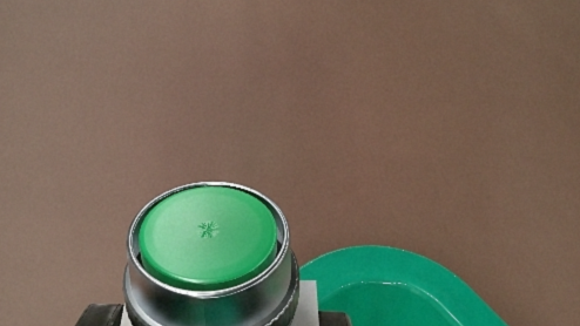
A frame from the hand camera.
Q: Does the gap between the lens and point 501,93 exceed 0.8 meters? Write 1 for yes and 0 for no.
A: 0
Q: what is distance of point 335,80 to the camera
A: About 35.0 centimeters.
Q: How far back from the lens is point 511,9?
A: About 38.9 centimeters.
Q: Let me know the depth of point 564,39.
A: About 37.8 centimeters.
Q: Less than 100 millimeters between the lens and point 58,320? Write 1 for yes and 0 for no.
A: 0
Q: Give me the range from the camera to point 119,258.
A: About 28.4 centimeters.
